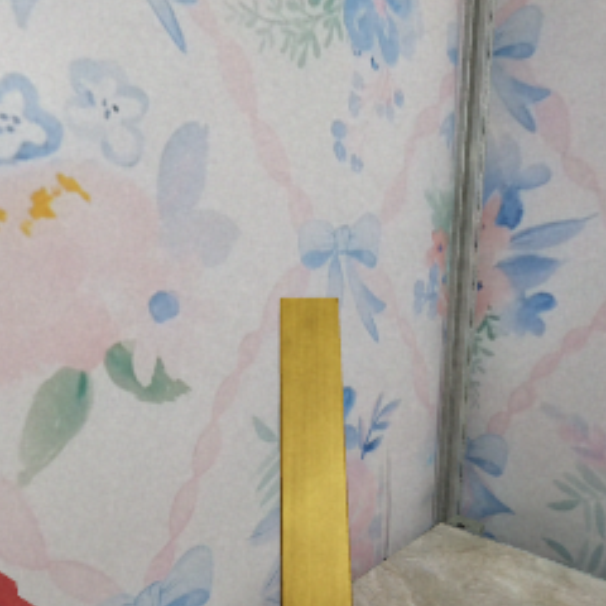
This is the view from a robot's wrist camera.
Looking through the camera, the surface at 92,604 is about 405 mm away.
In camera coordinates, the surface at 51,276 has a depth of 381 mm.
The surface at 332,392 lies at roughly 78 mm from the camera.
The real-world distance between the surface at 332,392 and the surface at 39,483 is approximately 373 mm.
